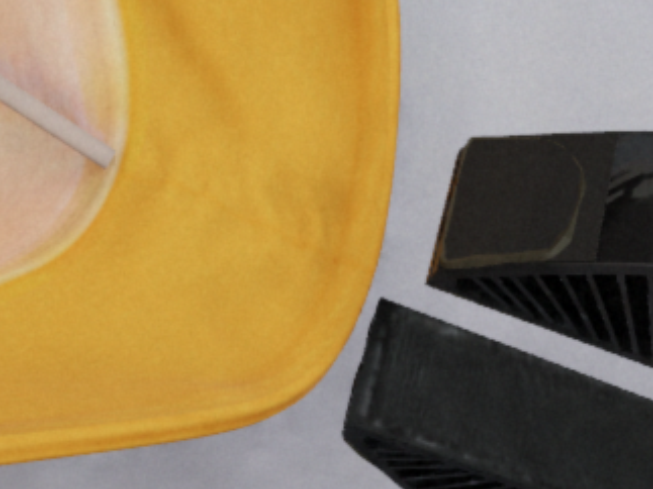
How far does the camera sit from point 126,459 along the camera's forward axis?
0.350 m

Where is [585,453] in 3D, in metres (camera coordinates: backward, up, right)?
(-0.304, -0.035, 0.044)

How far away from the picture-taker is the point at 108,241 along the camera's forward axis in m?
0.278

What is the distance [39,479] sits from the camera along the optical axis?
0.341 meters

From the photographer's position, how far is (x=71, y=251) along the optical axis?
0.275 meters

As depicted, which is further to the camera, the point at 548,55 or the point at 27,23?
the point at 548,55

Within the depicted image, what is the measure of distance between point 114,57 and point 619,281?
3.72 inches

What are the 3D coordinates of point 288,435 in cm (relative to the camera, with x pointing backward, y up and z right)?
(-36.9, -3.9, -0.8)

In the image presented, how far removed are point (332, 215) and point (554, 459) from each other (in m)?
0.056

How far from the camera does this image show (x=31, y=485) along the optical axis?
13.38 inches

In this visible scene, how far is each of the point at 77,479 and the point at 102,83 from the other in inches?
3.37

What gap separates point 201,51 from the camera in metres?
0.297

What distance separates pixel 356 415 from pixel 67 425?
80 mm

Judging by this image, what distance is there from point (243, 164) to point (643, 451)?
3.32 inches

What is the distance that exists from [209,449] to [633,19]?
0.156 meters

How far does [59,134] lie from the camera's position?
0.286 meters

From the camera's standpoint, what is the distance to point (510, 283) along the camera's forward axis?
0.259 m

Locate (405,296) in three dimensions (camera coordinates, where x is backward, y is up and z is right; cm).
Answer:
(-38.9, -1.1, 1.7)

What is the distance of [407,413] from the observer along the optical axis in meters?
0.299
